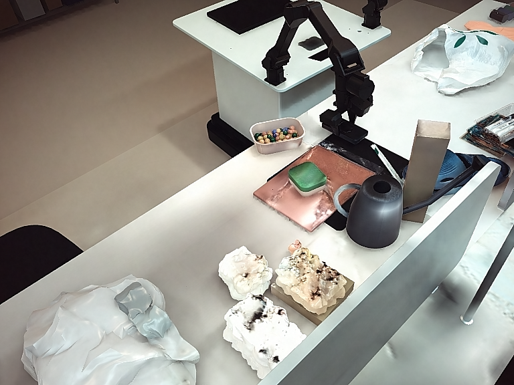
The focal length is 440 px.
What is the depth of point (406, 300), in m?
0.848
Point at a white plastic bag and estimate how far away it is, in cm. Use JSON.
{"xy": [479, 65], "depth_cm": 157.7}
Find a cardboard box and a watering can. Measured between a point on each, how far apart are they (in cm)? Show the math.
Cardboard box: pixel (418, 174), depth ≈ 105.2 cm
Watering can: pixel (379, 196), depth ≈ 101.9 cm
Gap across the image ≈ 11.6 cm
Depth gap = 105.2 - 101.9 = 3.3 cm
Straight-line distance = sqrt(gap across the image^2 + depth gap^2) = sqrt(11.6^2 + 3.3^2) = 12.1 cm
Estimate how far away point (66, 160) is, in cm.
263.5
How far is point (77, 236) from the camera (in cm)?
220.4
